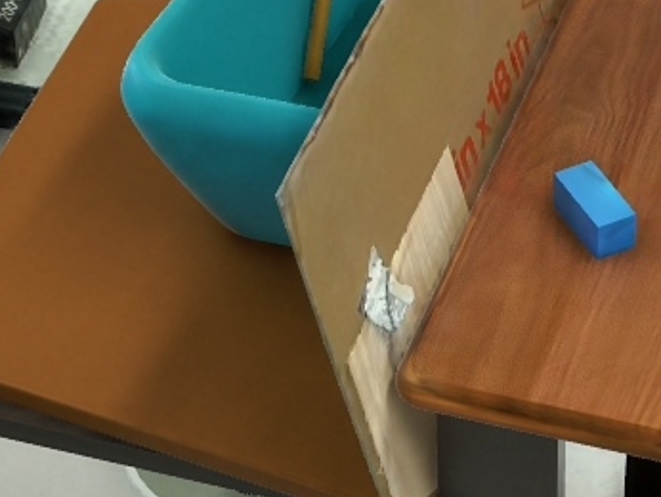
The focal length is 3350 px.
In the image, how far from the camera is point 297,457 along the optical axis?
2234 mm

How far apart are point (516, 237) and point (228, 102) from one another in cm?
22.2

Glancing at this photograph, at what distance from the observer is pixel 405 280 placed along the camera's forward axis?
214.6 cm

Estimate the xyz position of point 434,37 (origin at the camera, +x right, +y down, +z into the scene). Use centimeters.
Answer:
(6.8, -13.8, 218.9)

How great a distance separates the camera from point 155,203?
7.969 feet

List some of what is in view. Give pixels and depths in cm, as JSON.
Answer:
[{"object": "blue block", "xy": [614, 218], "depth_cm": 214.9}, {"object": "crumpled tape", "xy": [390, 308], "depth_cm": 211.4}]

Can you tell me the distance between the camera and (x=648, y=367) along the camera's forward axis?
82.22 inches

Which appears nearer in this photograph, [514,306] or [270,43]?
[514,306]

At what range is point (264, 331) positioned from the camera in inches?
91.56

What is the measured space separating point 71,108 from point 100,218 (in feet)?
0.423

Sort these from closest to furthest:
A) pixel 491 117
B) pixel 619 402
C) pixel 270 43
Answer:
pixel 619 402 → pixel 491 117 → pixel 270 43

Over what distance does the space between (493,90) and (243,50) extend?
0.773 feet

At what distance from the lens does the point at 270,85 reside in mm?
2482

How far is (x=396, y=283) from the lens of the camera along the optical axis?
2129mm

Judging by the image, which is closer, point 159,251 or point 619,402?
point 619,402

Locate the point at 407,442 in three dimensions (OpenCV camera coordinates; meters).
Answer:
(0.050, 0.124, 2.149)

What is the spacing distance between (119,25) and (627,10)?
43.5 centimetres

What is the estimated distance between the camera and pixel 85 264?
238.2 centimetres
